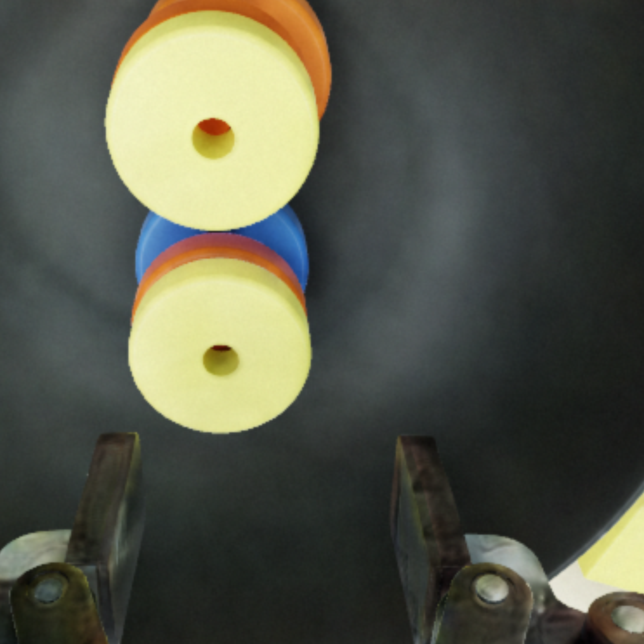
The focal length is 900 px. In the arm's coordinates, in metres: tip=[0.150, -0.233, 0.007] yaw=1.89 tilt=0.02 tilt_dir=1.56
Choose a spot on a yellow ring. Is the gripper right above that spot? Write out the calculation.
Yellow ring: pixel (191, 91)
Going straight down, the gripper lands at: (265, 418)
Offset right in the image ~ -0.013 m
Offset up in the image ~ 0.067 m
Image right, in the arm's axes = (cos(yaw), sin(yaw)) = (cos(1.89), sin(1.89)) = (-0.314, 0.949)
Image up, in the arm's axes = (-sin(yaw), cos(yaw)) = (-0.949, -0.314)
Move = offset right * image right + offset up * image up = -0.013 * (-0.314, 0.949) + 0.067 * (-0.949, -0.314) = (-0.060, -0.033) m
Goal = tip + move = (0.150, -0.233) + (-0.060, -0.033) = (0.090, -0.266) m
Length of the move = sqrt((-0.060)**2 + (-0.033)**2) = 0.068 m
Lined up (within 0.02 m)? 0.068 >= 0.02, so no
